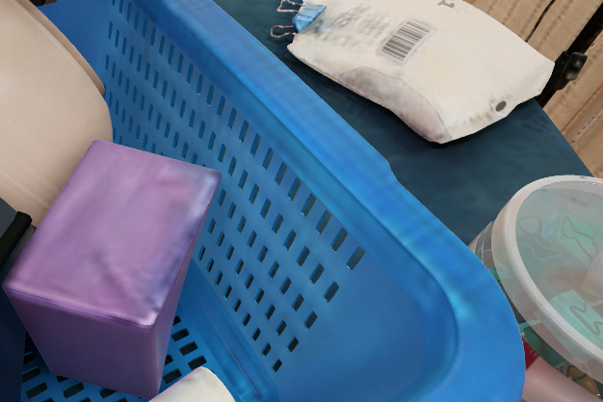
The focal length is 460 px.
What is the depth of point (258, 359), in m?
0.188
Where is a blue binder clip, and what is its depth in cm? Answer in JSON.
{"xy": [316, 10], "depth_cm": 34.3}
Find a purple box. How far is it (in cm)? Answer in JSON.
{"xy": [113, 334], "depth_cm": 13.6}
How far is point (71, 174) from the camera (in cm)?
16.2
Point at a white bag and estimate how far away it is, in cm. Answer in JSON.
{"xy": [406, 68], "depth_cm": 30.0}
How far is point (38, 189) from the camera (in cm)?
15.2
